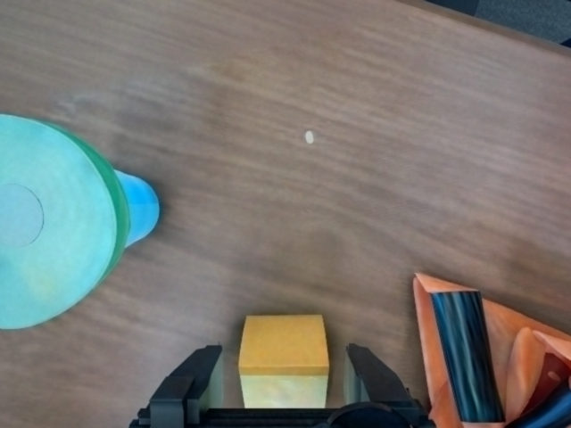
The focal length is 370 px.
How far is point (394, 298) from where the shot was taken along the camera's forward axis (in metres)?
0.18

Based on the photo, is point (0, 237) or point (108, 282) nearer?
point (0, 237)

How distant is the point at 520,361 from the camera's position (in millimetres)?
149

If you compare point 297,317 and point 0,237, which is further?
point 297,317

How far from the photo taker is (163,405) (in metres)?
0.11

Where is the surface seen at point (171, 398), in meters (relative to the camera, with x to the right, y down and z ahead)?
(-0.035, 0.057, 0.115)

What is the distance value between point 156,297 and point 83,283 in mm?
82

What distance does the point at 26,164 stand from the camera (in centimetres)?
10.3

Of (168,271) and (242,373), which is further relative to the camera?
(168,271)

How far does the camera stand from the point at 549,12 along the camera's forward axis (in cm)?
91.9

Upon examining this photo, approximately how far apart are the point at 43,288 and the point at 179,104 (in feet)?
0.34

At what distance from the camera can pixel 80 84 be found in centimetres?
17.7

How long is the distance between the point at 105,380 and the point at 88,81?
147mm

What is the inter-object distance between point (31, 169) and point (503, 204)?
0.19m

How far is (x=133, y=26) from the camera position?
0.18 metres

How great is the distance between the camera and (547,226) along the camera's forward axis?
0.18 m

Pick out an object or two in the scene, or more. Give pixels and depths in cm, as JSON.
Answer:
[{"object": "yellow cheese wedge", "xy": [290, 365], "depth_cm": 14.9}]

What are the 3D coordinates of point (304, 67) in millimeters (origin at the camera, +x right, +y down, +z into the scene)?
(9, -70, 176)
